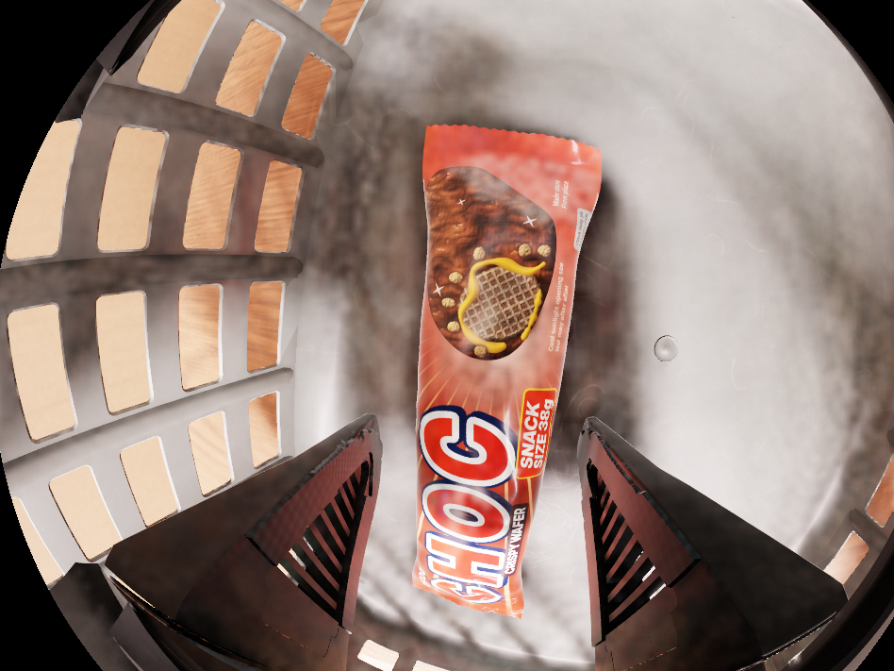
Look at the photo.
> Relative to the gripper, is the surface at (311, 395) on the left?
Yes.
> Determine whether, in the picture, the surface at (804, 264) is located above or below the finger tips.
Above.
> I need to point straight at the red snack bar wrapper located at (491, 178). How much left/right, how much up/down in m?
0.001 meters right, then 0.070 meters up.
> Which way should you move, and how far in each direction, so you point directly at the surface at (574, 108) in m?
0.026 meters right, then 0.095 meters up.
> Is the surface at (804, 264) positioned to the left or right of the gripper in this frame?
Right.
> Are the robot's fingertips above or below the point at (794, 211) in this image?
Below.
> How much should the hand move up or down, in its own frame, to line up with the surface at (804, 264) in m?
0.061 meters up.
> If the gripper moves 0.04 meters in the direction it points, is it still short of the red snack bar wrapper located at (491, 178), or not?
No.
